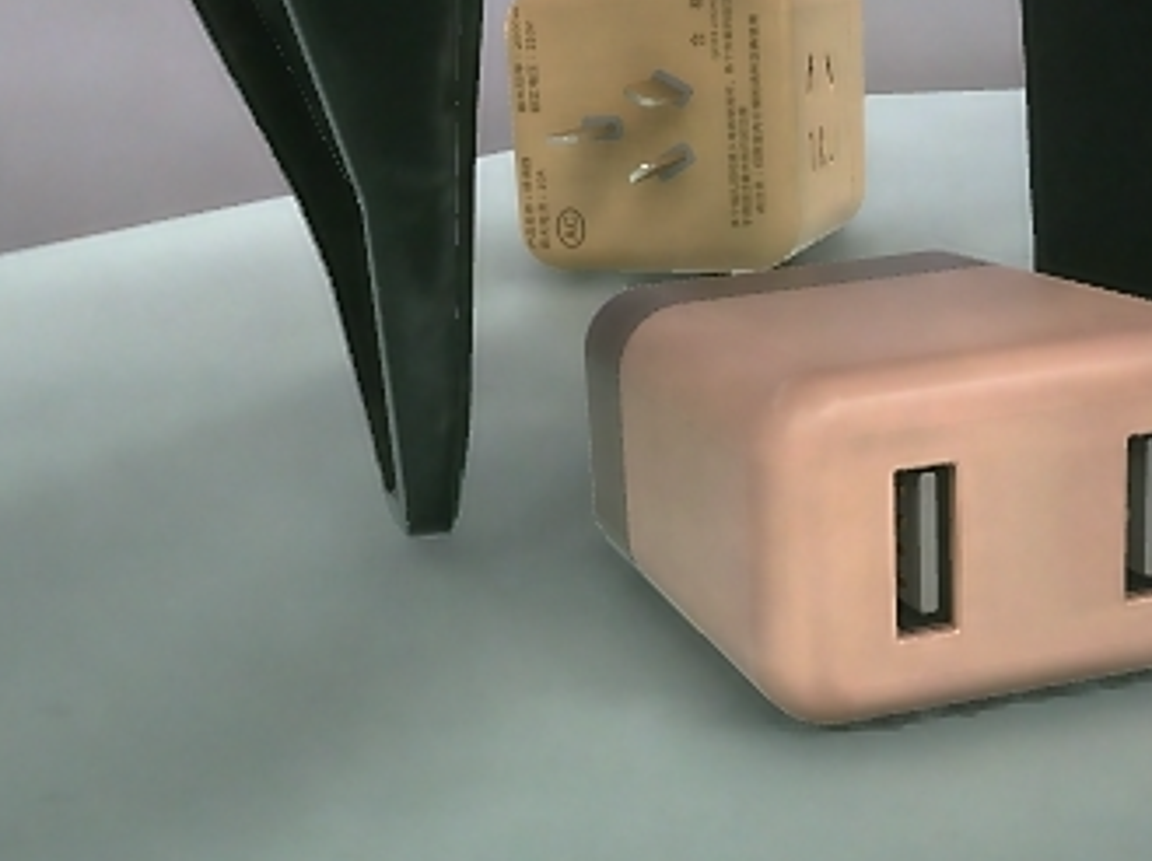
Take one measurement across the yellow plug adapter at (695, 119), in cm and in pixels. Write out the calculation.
Physical span: about 7.4 cm
Edge pixels: (511, 133), (864, 107)
Span in pixels = sqrt((864 - 511)^2 + (133 - 107)^2) = 354 px
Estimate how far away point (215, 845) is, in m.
0.106
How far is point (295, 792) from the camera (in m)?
0.112
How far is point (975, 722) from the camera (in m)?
0.114
